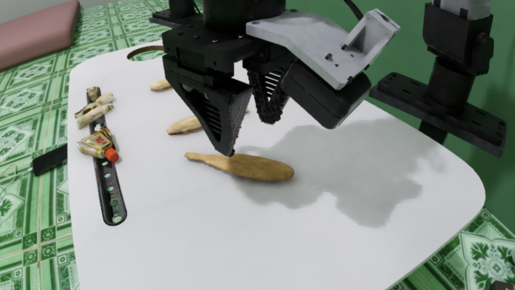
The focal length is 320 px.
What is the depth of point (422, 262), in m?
0.22
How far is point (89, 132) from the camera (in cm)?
34.3
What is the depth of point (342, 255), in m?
0.23
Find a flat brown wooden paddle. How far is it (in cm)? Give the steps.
Location: (244, 165)
Edges: (184, 155), (294, 173)
Size in the image = sqrt((294 - 184)^2 + (173 - 155)^2) = 111 px
True size: about 10.9 cm
Depth = focal length * true size / size in the image = 320 * 10.9 / 111 = 31.4 cm
